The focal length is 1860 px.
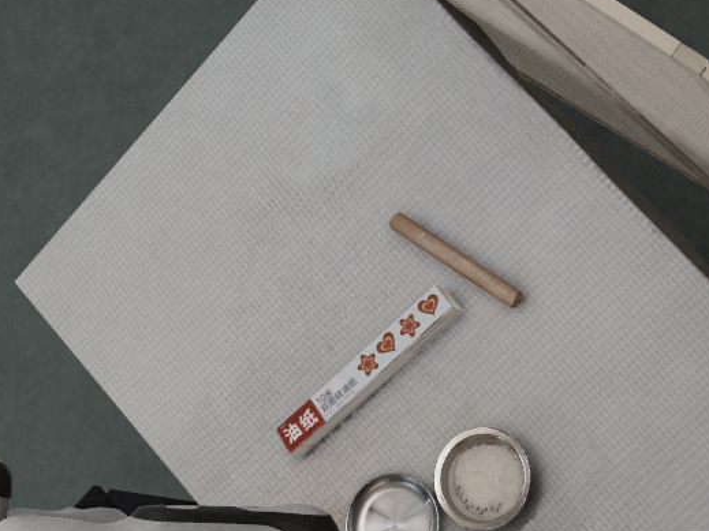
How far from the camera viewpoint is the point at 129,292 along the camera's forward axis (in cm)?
280.8

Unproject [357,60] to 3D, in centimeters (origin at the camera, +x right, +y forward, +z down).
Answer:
(0.4, 271.6, -29.8)

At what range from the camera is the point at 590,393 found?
246.5 cm

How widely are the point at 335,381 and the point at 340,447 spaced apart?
0.318 ft

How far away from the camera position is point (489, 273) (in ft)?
8.32

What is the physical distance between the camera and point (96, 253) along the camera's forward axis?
2847 mm

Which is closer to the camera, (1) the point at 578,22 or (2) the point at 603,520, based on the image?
(1) the point at 578,22

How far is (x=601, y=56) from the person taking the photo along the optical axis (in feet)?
6.68

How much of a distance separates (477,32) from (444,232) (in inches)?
13.18

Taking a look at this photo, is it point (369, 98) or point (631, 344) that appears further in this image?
point (369, 98)

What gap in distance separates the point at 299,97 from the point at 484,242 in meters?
0.38

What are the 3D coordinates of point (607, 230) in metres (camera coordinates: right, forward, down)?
(0.340, 2.500, -0.048)

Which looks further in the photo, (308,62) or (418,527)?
(308,62)

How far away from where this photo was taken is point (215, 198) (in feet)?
9.10

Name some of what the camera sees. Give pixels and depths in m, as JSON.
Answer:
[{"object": "brown rolling pin", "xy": [424, 242], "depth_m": 2.584}, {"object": "metal bowl", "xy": [452, 451], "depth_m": 2.498}, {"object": "steel plate", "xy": [385, 527], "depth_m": 2.554}]

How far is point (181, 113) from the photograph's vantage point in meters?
2.83

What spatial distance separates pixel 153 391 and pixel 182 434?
84 mm

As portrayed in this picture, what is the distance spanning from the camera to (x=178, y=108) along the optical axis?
2834mm
